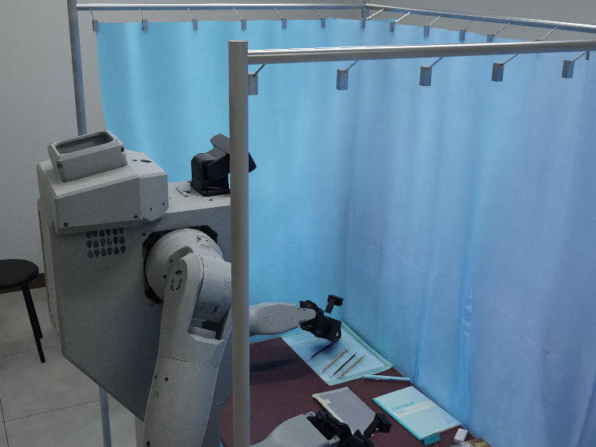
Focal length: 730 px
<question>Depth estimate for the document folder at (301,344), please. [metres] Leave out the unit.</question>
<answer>2.3</answer>
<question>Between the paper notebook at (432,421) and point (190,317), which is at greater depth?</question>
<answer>paper notebook at (432,421)</answer>
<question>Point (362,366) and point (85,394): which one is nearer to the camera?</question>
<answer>point (362,366)</answer>
